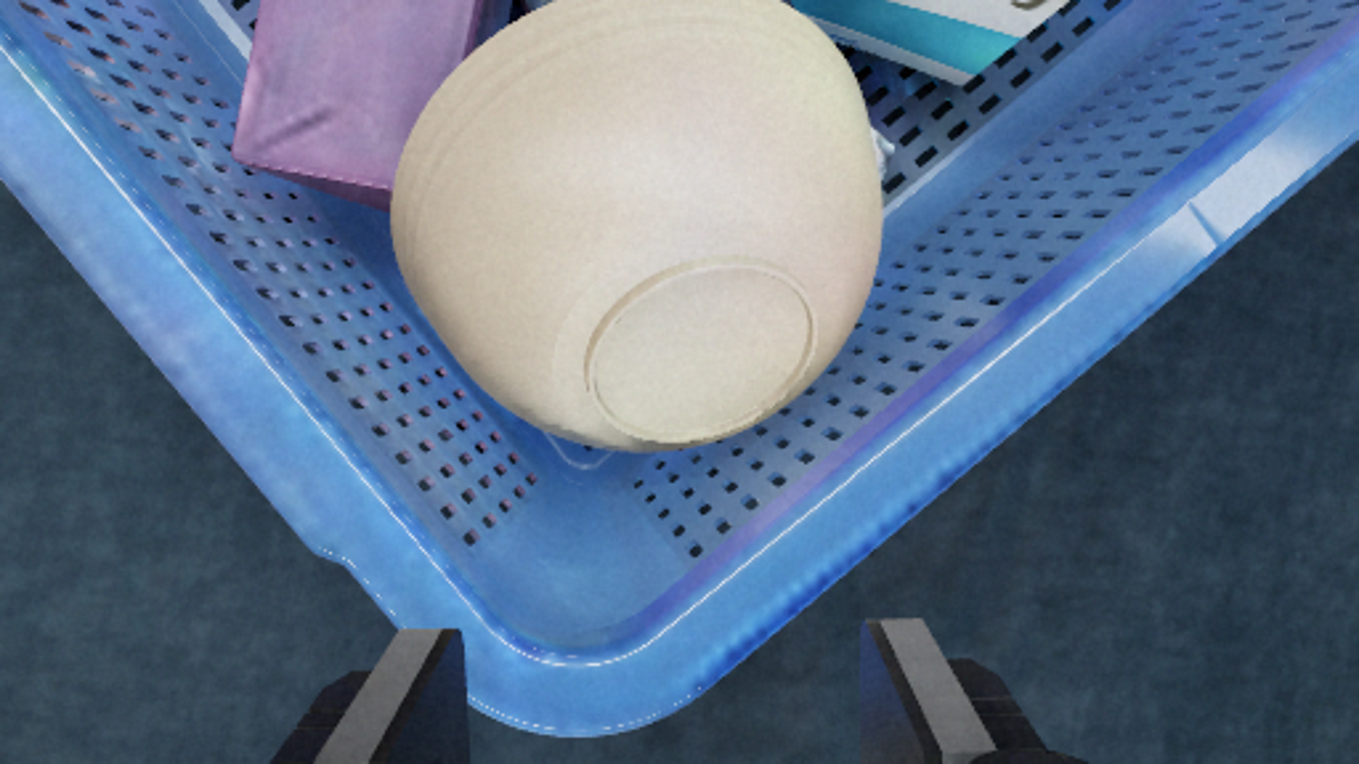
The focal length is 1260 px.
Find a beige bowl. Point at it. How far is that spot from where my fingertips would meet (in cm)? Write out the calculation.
Where the fingertips would meet: at (663, 715), depth ≈ 14.7 cm
Beige bowl: at (720, 202), depth ≈ 24.7 cm
Forward = object depth − fingertip depth = 24.7 − 14.7 = 10.0 cm
Right of the fingertips ≈ 1.0 cm
Down from the fingertips ≈ -7.4 cm
Distance = √(forward² + right² + down²) = √(10.0² + 1.0² + (-7.4)²) = 12.5 cm
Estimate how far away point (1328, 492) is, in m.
0.371
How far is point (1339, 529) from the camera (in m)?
0.371
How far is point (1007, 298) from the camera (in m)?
0.269
